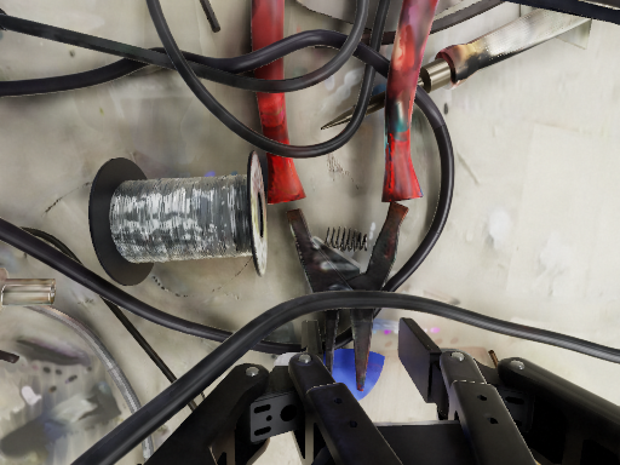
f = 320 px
Operator: Should you shift left or right to be lined up with pixel (563, 89)? Format: JSON
Robot: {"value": "right"}
Operator: What's the left/right, up/down, in/out move that gets the jaws onto pixel (9, 156)? I need it in centimetres. Format: JSON Positive means right and down and forward.
Robot: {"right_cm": -16.7, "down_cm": -8.9, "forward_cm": 0.7}
Operator: State whether pixel (509, 267) appears left or right of the gripper. Format: JSON
Robot: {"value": "right"}
Operator: How far does the hand have to reach forward to get level with pixel (563, 89)? I need it in centimetres. Format: JSON
Robot: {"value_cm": 0.9}
Operator: Robot, how far forward along the tool axis is pixel (509, 267) from your fingertips? I need it in centimetres. Format: JSON
Robot: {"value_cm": 0.9}
Operator: Using the camera on my hand, how far up or down is pixel (563, 89) from where I point? I need it in centimetres. Format: JSON Count down as positive.
Robot: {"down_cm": -12.3}
